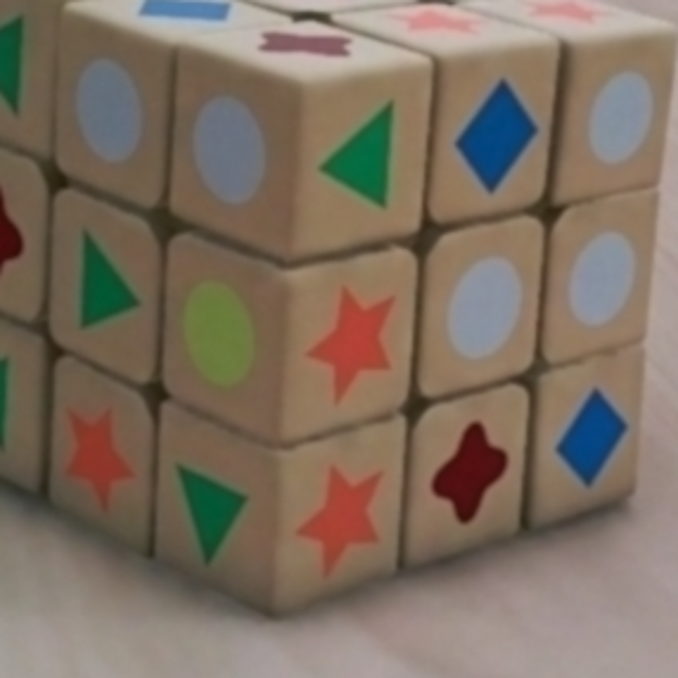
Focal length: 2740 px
From pixel (389,145), how far is the wooden puzzle cube seen at (297,188) in inches? Digits only.
0.5
distance from camera to the wooden puzzle cube seen at (297,188) in inches? Digits only.
10.4
Estimate the distance between the camera and pixel (577,435). Answer in inches. Digits only.
11.9
